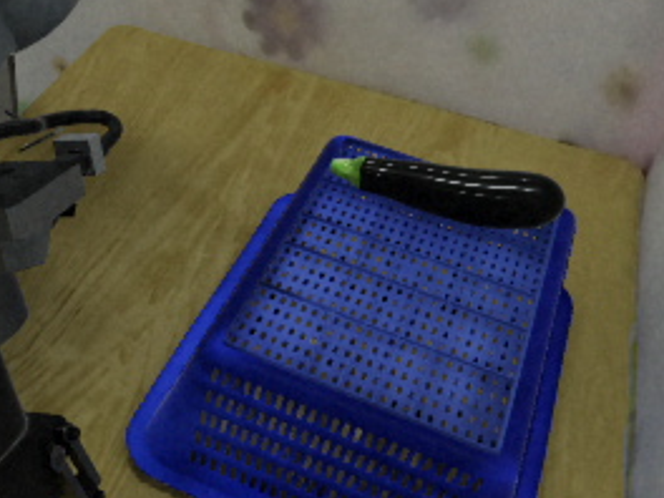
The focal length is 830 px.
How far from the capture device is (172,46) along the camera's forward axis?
970 mm

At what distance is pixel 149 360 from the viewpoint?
0.616m

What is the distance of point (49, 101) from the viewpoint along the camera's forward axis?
844mm

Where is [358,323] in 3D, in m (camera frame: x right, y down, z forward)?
(0.014, 0.049, 0.545)

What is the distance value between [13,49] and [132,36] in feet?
2.228

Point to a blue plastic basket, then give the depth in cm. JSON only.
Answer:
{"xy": [514, 481], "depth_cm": 48.9}

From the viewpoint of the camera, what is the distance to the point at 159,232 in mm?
727

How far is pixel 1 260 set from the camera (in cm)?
24.2

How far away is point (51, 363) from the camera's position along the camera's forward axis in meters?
0.593

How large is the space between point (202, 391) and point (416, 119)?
0.516m

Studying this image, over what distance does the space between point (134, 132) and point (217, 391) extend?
1.333 feet

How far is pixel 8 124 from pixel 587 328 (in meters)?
0.574

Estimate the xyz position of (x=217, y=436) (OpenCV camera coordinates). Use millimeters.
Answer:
(-74, 120, 521)

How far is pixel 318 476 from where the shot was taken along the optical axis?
1.682 feet

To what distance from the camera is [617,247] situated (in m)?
0.839
